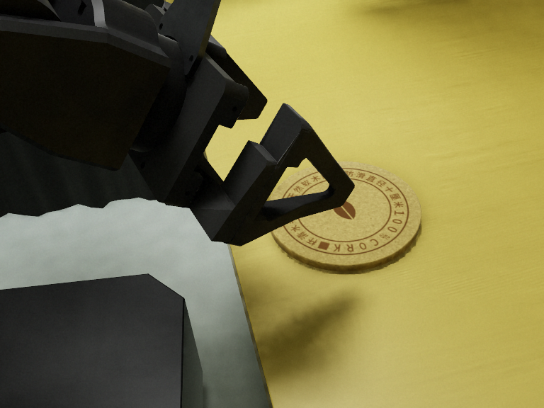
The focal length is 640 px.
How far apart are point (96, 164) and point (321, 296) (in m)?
0.157

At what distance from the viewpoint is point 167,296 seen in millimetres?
1029

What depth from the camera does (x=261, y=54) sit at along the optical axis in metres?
0.589

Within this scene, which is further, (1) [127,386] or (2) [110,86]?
(1) [127,386]

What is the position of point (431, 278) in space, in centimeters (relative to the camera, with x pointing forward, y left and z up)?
(37.6, -9.3, -4.4)

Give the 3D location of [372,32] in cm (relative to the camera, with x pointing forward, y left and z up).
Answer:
(60.4, -9.5, 16.1)

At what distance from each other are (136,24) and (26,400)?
0.779m

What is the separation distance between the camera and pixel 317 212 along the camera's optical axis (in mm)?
333

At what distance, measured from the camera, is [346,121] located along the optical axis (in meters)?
0.500

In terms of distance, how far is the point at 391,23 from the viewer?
61.5cm

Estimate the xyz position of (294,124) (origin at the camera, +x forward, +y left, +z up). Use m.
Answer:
(0.277, -0.010, 0.034)

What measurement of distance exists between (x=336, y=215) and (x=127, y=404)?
59.9 centimetres

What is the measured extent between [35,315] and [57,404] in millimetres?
177

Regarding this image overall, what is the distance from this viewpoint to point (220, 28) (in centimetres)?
63.2

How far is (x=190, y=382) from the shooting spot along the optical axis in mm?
995

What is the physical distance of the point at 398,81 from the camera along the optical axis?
21.16 inches

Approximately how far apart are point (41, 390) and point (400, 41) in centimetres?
69.2

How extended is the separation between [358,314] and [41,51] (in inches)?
8.54

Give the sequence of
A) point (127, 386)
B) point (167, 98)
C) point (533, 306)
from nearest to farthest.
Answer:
point (167, 98) → point (533, 306) → point (127, 386)

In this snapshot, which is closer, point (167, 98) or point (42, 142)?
point (42, 142)

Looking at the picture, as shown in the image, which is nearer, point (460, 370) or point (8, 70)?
point (8, 70)

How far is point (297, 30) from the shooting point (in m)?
0.618

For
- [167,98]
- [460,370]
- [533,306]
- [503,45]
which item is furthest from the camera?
[503,45]
